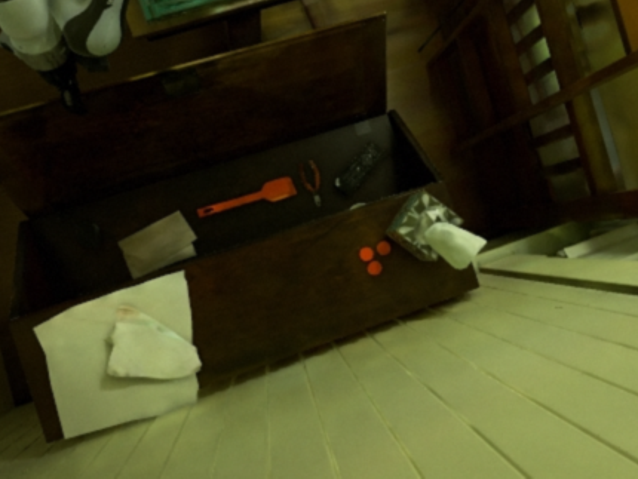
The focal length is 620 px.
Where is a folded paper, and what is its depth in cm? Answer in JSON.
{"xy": [156, 248], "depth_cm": 159.9}
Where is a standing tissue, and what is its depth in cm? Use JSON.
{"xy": [454, 242], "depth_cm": 128.4}
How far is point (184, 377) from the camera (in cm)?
135.0
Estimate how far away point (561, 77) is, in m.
1.58
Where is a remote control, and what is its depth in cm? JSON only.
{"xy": [352, 172], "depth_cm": 167.7}
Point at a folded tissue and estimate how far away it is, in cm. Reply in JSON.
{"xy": [143, 347], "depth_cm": 132.4}
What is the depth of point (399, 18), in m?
2.59
